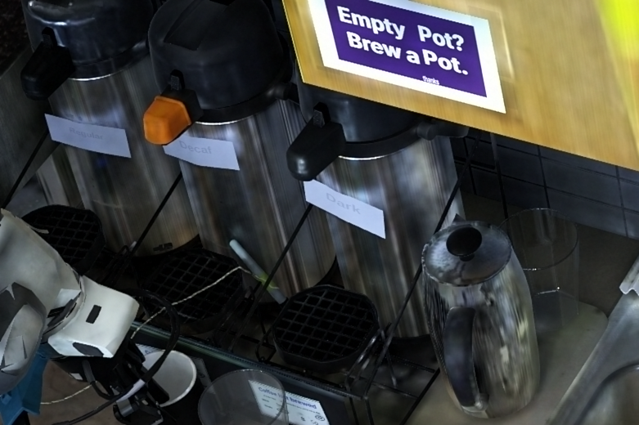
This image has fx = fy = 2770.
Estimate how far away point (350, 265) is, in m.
2.986
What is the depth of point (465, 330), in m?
2.814
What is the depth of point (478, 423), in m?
2.968
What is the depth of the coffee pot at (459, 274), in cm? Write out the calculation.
Real size ≈ 22.8 cm
Edge pixels: (459, 215), (500, 417)
Size in the image = √((500 - 459)² + (417 - 215)²) = 206 px
Depth = focal length · real size / size in the image = 2770 · 22.8 / 206 = 306.6 cm
